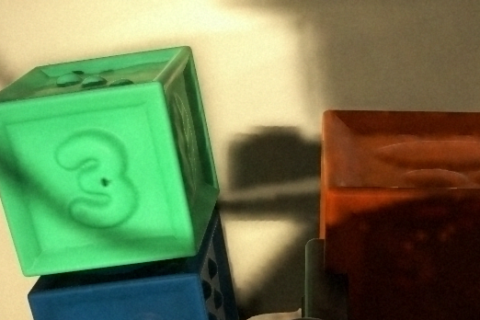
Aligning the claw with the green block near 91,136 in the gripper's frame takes 92 mm to the left and 6 mm up.
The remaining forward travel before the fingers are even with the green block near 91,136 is 80 mm.
